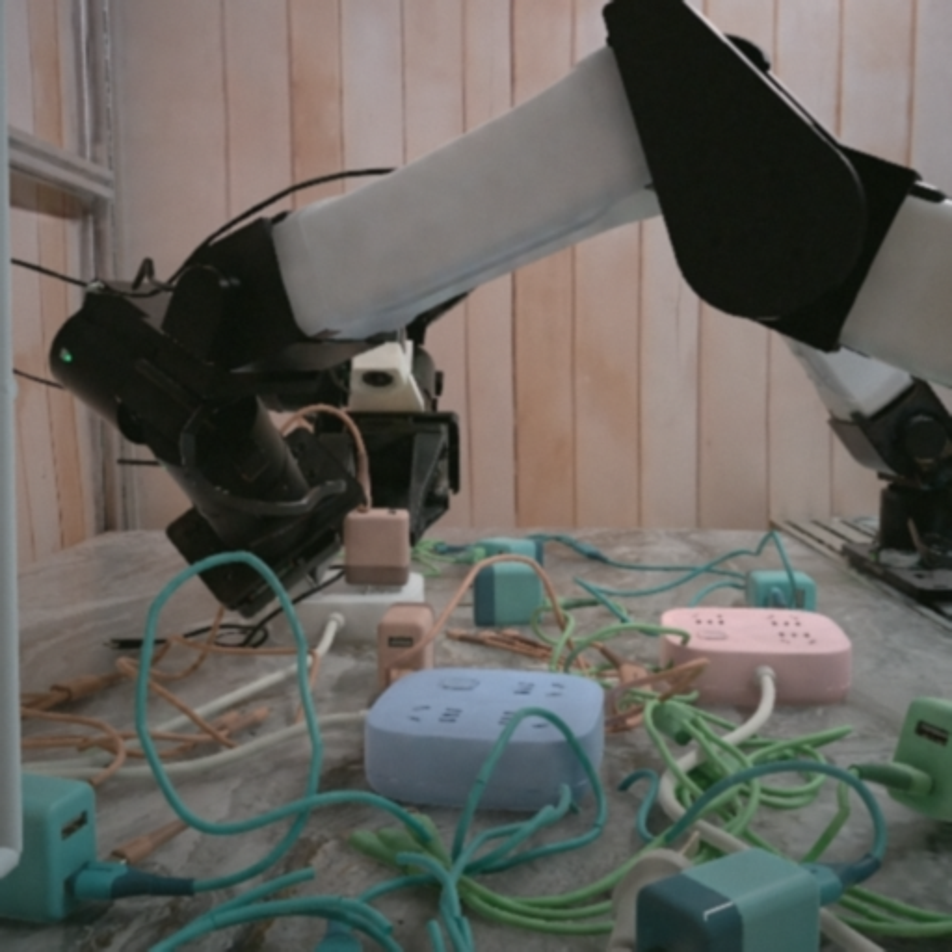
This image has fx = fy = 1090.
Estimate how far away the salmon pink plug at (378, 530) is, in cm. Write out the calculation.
Actual size ≈ 4.1 cm
Opposite edges: (344, 530), (408, 530)
Size in pixels = 408 - 344 = 64 px
Depth = focal length · actual size / size in pixels = 1090 · 4.1 / 64 = 69.8 cm
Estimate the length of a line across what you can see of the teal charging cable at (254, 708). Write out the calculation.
Actual size ≈ 10.9 cm
Opposite edges: (219, 554), (287, 851)
Size in pixels = √((287 - 219)² + (851 - 554)²) = 305 px
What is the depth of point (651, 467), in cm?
121.4
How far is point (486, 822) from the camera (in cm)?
42.3
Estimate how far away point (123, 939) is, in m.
0.340
